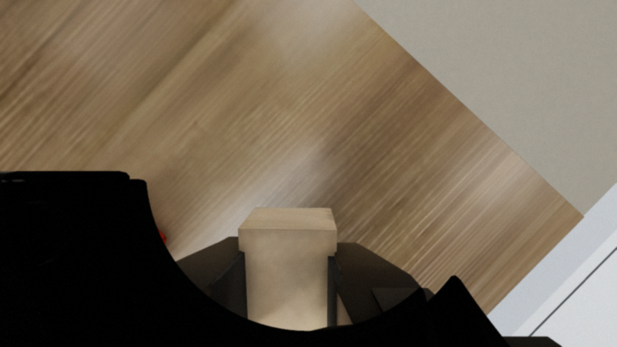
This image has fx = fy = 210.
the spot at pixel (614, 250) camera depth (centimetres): 13.4
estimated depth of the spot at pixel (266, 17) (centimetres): 12.7
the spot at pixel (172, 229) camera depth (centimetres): 12.6
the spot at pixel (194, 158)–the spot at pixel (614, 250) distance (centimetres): 27.3
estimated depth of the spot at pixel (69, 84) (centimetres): 12.9
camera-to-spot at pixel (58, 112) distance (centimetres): 12.9
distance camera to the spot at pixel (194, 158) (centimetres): 12.7
